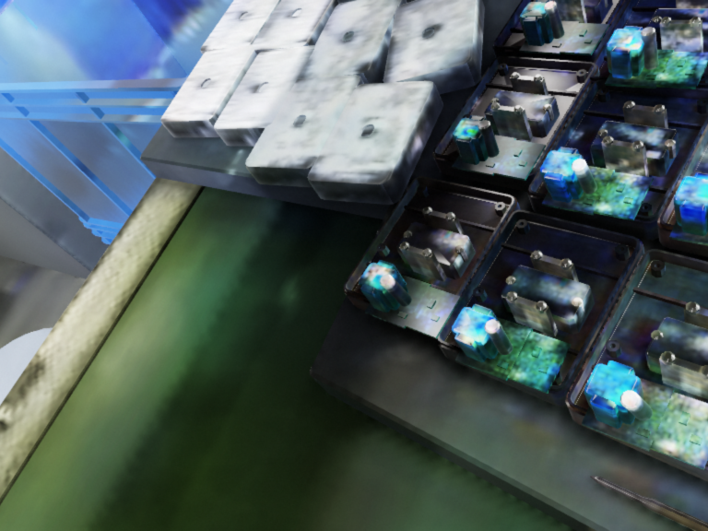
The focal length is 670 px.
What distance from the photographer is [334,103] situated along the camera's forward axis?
1.672 ft

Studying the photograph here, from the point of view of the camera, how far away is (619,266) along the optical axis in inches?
13.71

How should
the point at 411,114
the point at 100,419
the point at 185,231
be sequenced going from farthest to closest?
1. the point at 185,231
2. the point at 100,419
3. the point at 411,114

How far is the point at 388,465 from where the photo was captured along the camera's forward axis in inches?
15.12

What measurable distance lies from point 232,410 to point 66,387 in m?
0.166

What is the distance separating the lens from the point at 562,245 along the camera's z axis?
368 millimetres

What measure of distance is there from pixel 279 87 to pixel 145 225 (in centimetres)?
18.0

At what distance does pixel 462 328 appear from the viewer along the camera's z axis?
0.327m

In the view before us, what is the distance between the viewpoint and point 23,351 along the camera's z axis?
106.4 centimetres

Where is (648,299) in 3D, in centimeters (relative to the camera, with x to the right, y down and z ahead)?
(14.2, 1.6, 33.2)

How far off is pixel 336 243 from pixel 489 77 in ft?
0.521

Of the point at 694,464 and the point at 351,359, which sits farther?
the point at 351,359

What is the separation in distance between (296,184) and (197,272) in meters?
0.116

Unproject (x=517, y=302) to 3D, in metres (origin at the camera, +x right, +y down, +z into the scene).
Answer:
(0.080, 0.018, 0.332)

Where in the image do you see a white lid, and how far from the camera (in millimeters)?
(367, 152), 462 millimeters

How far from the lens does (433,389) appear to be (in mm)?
364

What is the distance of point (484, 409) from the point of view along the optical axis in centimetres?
34.6

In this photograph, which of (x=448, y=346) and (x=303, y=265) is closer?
(x=448, y=346)
